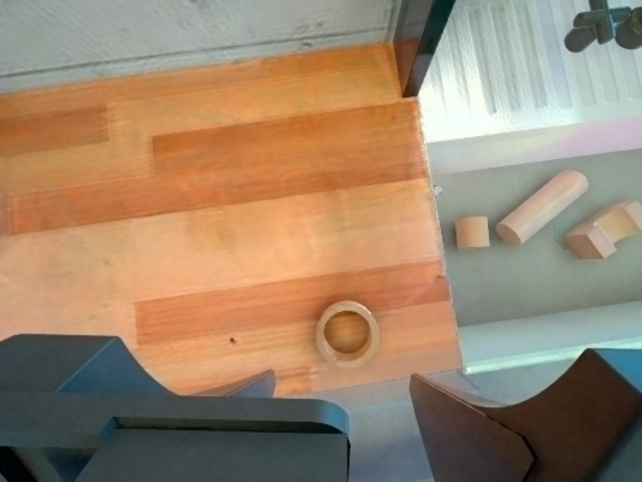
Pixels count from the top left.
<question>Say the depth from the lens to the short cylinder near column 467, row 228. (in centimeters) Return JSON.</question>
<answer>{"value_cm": 25.9}</answer>
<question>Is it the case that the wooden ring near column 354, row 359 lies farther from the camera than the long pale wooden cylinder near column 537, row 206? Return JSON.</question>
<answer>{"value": false}</answer>
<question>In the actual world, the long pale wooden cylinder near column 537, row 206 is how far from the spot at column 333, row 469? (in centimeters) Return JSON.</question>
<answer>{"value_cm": 31.0}</answer>
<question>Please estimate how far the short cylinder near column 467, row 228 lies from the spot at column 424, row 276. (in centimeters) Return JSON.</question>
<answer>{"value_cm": 10.0}</answer>
